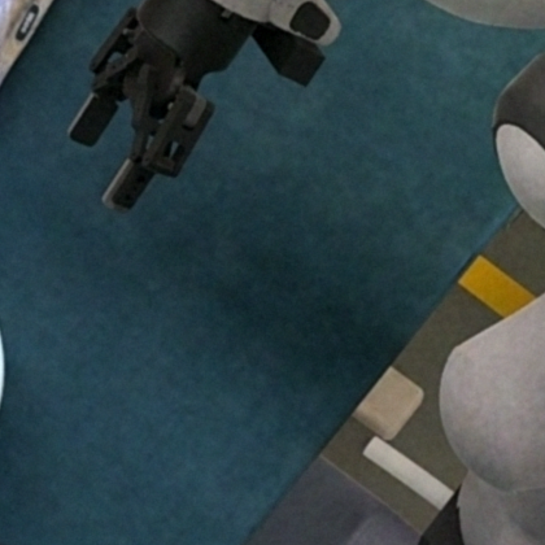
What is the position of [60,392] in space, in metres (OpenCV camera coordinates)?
(-0.163, 0.092, 1.731)

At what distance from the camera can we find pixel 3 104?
1824 millimetres

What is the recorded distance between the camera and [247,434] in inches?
67.94

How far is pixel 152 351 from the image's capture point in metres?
1.75

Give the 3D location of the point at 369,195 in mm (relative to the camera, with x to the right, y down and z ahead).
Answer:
(78, -62, 1810)

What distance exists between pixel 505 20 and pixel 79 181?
0.69m

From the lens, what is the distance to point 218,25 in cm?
151.5

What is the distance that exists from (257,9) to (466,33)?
0.40 meters

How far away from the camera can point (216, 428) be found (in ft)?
5.66

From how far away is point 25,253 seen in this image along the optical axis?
1774mm

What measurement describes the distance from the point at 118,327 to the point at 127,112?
0.617 feet

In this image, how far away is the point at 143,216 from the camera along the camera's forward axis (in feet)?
5.88

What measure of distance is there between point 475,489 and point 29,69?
1.658 feet

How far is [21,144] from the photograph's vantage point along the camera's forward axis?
1.81 meters

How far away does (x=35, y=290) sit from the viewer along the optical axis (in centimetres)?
176.2

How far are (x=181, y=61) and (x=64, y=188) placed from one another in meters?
0.30

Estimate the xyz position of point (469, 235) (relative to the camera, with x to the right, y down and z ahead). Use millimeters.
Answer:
(157, -30, 1801)

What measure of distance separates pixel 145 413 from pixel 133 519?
85 mm
